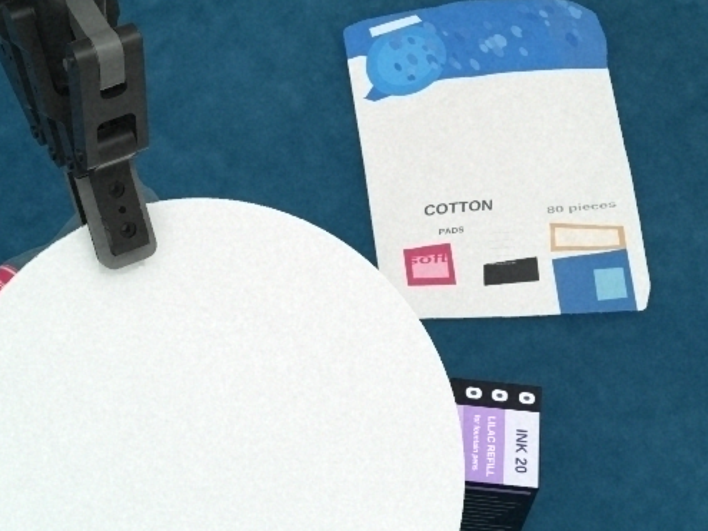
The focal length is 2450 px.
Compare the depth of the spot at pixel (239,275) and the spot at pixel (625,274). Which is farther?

spot at pixel (625,274)

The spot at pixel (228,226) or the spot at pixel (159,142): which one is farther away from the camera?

spot at pixel (159,142)

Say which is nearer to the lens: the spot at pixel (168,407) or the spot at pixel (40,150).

spot at pixel (168,407)

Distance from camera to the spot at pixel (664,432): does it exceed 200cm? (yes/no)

no

